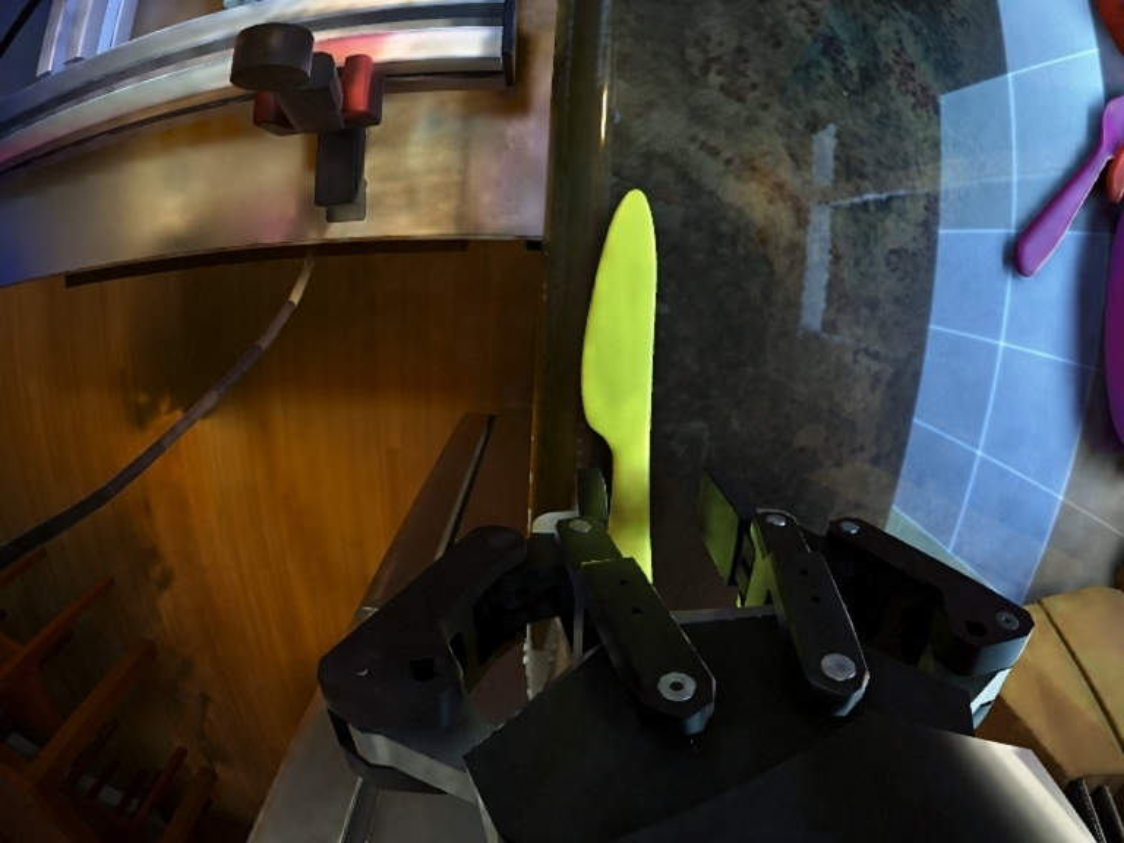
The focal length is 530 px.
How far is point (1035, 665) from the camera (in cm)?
15.5
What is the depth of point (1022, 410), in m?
0.175
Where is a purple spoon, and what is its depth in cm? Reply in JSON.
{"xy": [1028, 245], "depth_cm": 14.9}
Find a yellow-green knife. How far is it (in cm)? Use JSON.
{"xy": [622, 284], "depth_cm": 15.6}
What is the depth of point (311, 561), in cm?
121.3
